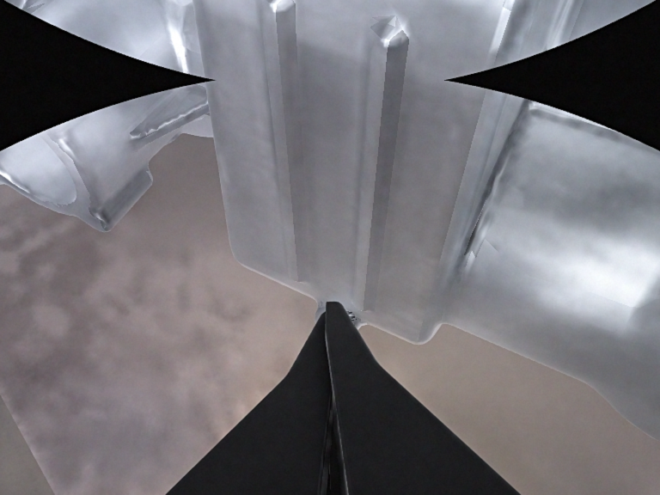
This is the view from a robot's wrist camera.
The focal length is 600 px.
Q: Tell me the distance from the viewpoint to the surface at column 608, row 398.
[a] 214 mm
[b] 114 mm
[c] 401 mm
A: a
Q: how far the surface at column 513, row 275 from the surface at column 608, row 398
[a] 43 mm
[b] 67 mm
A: b
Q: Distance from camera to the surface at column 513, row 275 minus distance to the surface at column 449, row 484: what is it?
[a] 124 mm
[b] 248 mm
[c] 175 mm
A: a
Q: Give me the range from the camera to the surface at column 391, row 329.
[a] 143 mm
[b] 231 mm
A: b
